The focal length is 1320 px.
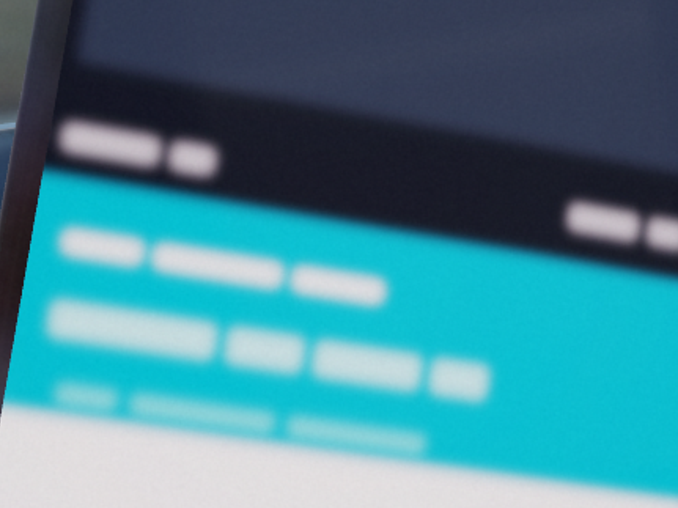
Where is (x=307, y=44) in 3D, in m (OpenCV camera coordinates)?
(-0.003, -0.019, 0.123)

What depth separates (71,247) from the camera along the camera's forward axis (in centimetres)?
11.8

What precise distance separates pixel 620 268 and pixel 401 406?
0.083ft

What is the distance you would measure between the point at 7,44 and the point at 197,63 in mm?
91

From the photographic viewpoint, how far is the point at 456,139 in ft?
0.410

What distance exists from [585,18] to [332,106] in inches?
1.05

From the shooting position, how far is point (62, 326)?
0.118 meters

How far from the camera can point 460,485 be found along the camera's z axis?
12.4cm

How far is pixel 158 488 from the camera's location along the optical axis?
11.9 cm

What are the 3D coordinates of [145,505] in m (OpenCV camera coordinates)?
(-0.017, 0.022, 0.118)

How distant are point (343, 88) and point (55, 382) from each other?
0.123 ft

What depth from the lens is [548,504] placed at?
0.411 ft

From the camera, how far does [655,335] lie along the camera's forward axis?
128 mm

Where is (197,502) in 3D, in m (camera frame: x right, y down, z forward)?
(-0.013, 0.022, 0.119)

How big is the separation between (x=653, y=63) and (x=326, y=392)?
45 millimetres

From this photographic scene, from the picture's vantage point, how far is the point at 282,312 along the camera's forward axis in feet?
0.398

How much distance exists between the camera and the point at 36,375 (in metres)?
0.117
